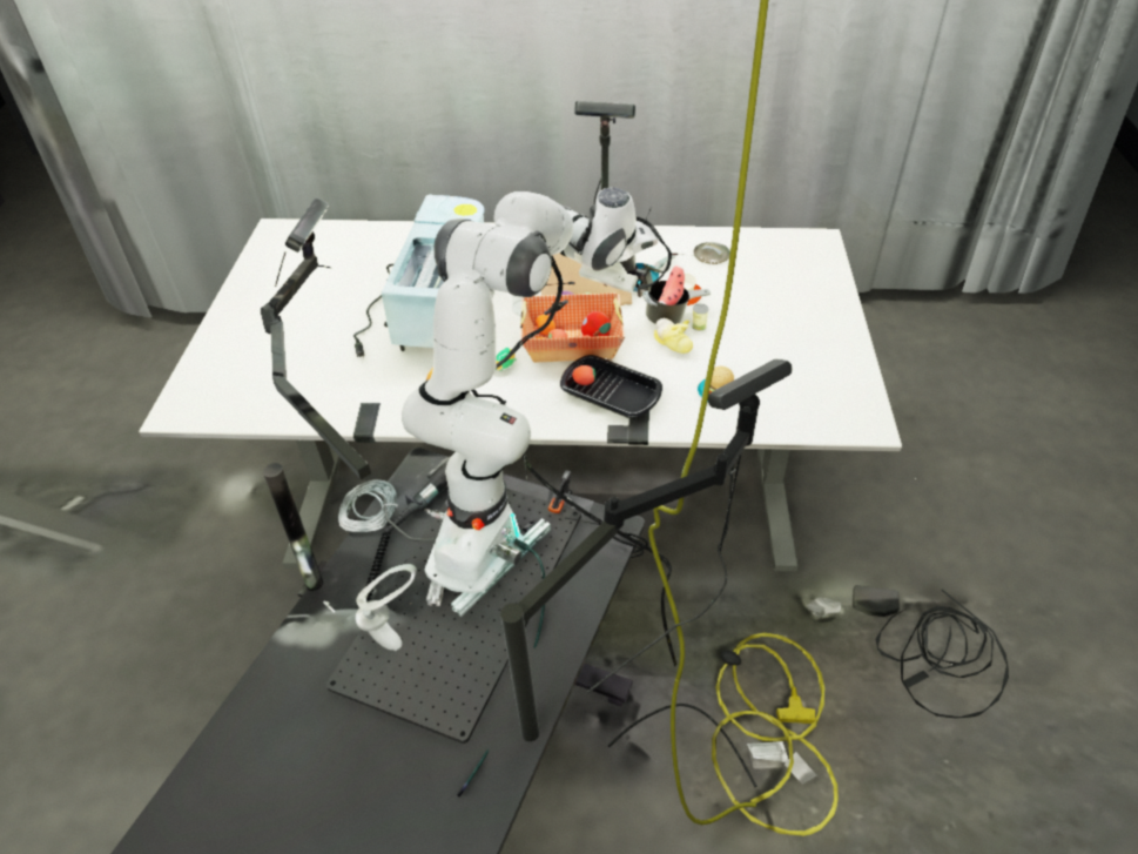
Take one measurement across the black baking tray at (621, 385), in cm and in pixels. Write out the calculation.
Real size ≈ 25.6 cm
Opposite edges: (566, 369), (656, 403)
Apparent size = √((656 - 566)² + (403 - 369)²) = 96 px
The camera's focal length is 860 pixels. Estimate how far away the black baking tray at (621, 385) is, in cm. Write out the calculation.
Depth = focal length · real size / apparent size = 860 · 25.6 / 96 = 229.3 cm
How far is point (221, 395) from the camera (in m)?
2.171
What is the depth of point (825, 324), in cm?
239.1
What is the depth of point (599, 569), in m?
1.858
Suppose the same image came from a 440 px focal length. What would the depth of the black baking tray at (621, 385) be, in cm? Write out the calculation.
Depth = focal length · real size / apparent size = 440 · 25.6 / 96 = 117.3 cm
